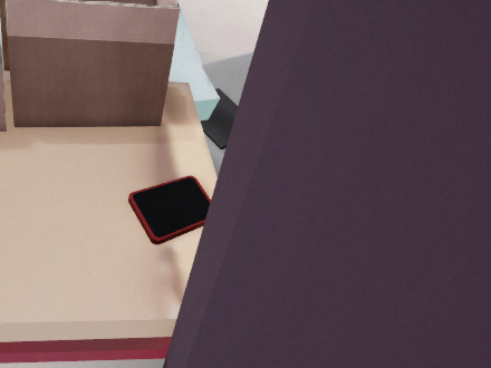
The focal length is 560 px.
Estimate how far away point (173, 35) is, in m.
0.72
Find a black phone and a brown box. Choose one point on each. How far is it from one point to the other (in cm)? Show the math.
Black phone: at (162, 206), depth ≈ 71.9 cm
Brown box: at (103, 64), depth ≈ 71.7 cm
Gap in the image plane ≈ 19.8 cm
Depth gap = 71.9 − 71.7 = 0.2 cm
Total distance = √(gap in the image plane² + depth gap²) = √(19.8² + 0.2²) = 19.8 cm
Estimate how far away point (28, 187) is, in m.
0.69
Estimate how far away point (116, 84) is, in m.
0.75
